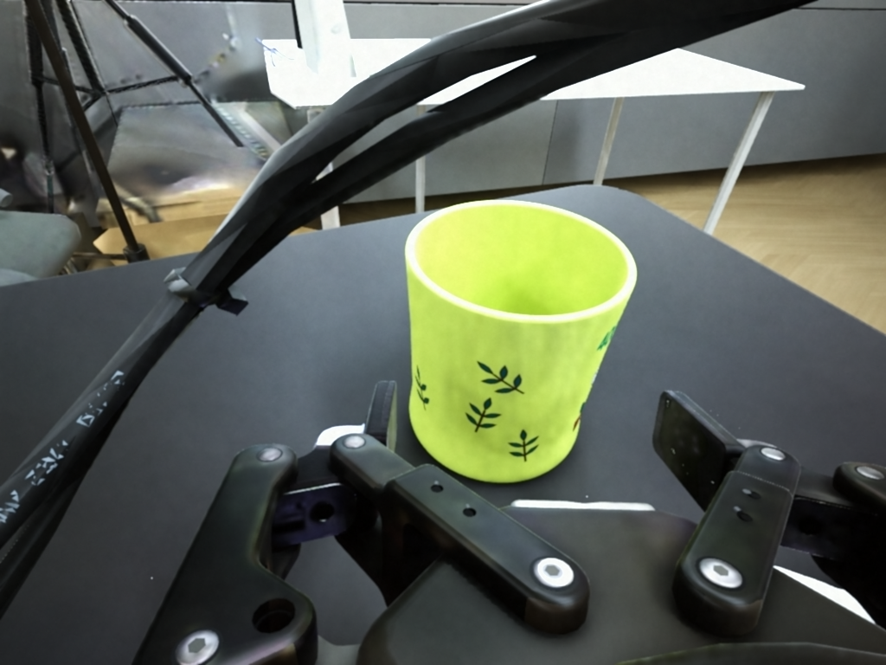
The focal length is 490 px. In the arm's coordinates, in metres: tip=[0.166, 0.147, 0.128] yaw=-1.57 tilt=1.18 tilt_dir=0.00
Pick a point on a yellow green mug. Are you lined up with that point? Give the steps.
Yellow green mug: at (507, 267)
Going straight down, the gripper lands at: (502, 488)
Offset right in the image ~ 0.001 m
Offset up in the image ~ 0.080 m
Image right, in the arm's axes = (cos(yaw), sin(yaw)) = (cos(-1.57), sin(-1.57)) = (0.001, -1.000)
Image up, in the arm's axes = (-sin(yaw), cos(yaw)) = (1.000, 0.001)
Move = offset right * image right + offset up * image up = 0.001 * (0.001, -1.000) + 0.080 * (1.000, 0.001) = (0.080, -0.001) m
Target = tip + move = (0.166, 0.147) + (0.080, -0.001) = (0.246, 0.146) m
Distance to move = sqrt(0.080**2 + (-0.001)**2) = 0.080 m
Lined up (within 0.02 m)? 0.080 >= 0.02, so no
